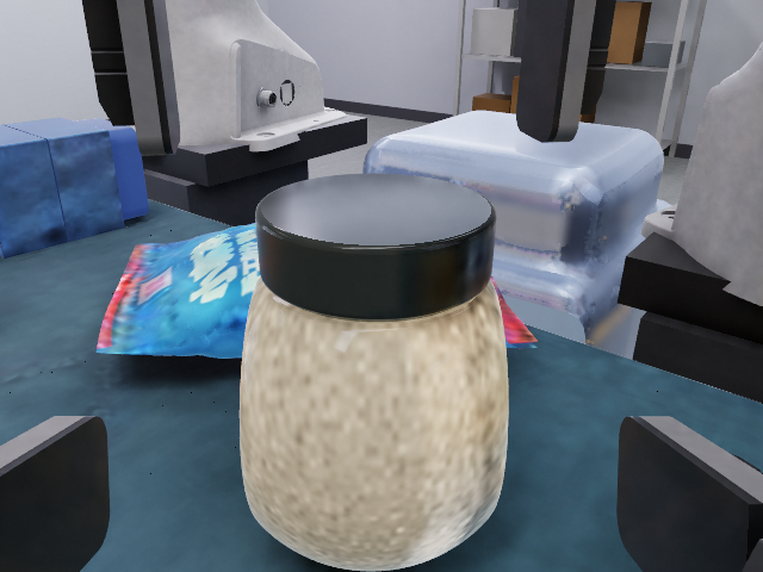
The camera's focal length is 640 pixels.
### Determine the axial distance between the fingertips and point (81,249).
Options: 35.3 in | 10.8 in | 16.1 in | 23.8 in
10.8 in

### How much should the hand move in the plane normal to the approach direction to point right at point (250,271)?
Options: right: 2.0 in and up: 1.0 in | left: 2.0 in and up: 1.0 in | left: 2.0 in and down: 1.0 in | right: 2.0 in and down: 1.0 in
left: 2.0 in and up: 1.0 in

### how far forward along the approach axis is point (124,493) relative to the finger tips
Options: 3.4 in | 4.8 in
3.4 in

### Right or left: which way to slide the gripper toward point (81,249)?
Options: left | right
left

### With depth held fixed, what translation aligns the gripper with point (124,493)?
Options: right: 3.1 in and down: 1.6 in | right: 3.1 in and up: 1.6 in | left: 3.1 in and down: 1.6 in | left: 3.1 in and up: 1.6 in
left: 3.1 in and down: 1.6 in

